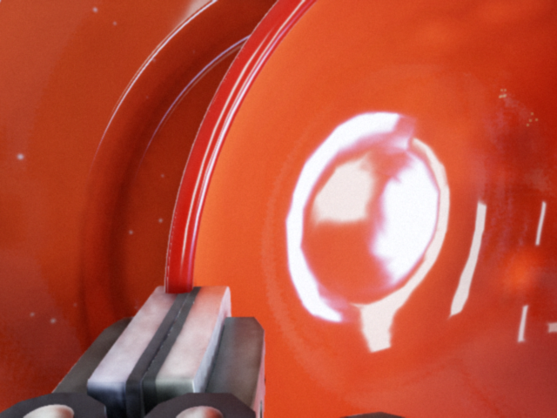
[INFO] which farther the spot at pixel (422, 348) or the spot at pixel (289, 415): The spot at pixel (422, 348).
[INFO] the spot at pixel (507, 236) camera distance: 186 millimetres.
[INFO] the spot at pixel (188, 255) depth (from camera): 90 millimetres.
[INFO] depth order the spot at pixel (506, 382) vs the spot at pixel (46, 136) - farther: The spot at pixel (506, 382).
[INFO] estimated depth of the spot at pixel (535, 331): 178 millimetres.
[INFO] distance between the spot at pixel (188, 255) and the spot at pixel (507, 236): 138 millimetres.
